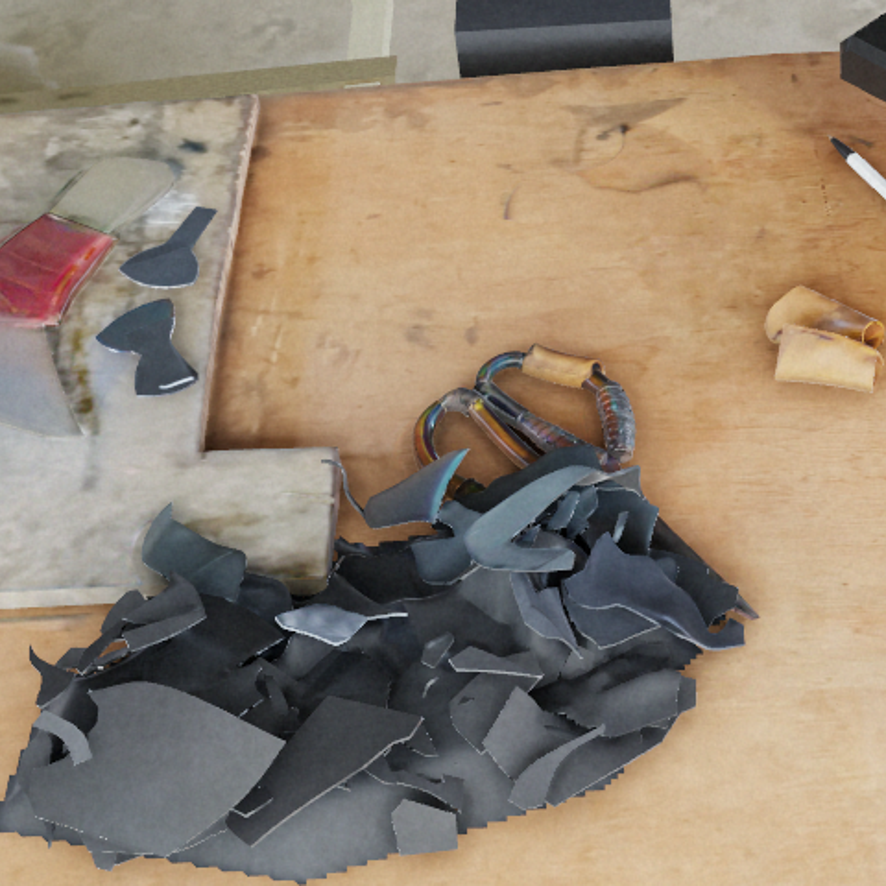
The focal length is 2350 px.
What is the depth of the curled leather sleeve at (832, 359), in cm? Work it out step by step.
Real size: about 5.7 cm
Edges: (779, 351), (881, 368)
Size in the image = sqrt((881 - 779)^2 + (368 - 351)^2) = 103 px
Depth = focal length * real size / size in the image = 2350 * 5.7 / 103 = 130.0 cm
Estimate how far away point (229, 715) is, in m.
1.056
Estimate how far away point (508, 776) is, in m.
1.065
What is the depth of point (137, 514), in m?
1.208
